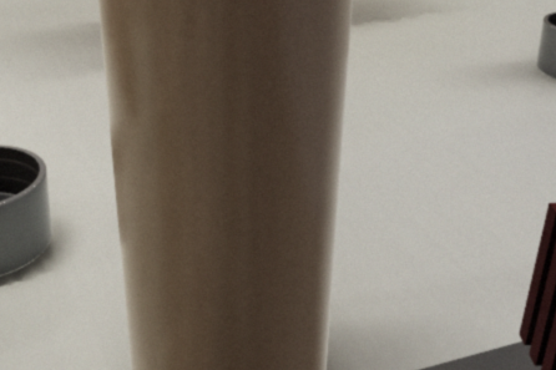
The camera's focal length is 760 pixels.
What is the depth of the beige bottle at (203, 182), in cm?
18.0
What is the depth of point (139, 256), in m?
0.18
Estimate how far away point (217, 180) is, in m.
0.16
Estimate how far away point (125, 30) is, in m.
0.15
